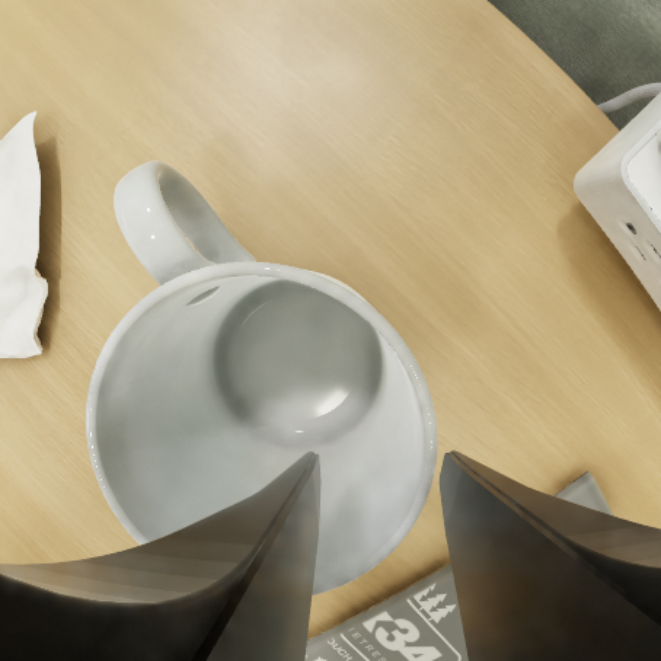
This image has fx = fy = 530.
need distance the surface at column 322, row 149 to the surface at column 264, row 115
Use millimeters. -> Roughly 32 mm.
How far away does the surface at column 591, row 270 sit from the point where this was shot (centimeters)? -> Roughly 23.4 cm.
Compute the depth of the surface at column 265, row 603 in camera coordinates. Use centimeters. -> Roughly 5.1 cm.
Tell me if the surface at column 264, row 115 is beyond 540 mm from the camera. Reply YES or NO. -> NO.
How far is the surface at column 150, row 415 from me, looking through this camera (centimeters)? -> Roughly 16.2 cm.
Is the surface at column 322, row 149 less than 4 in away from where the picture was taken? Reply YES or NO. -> NO.
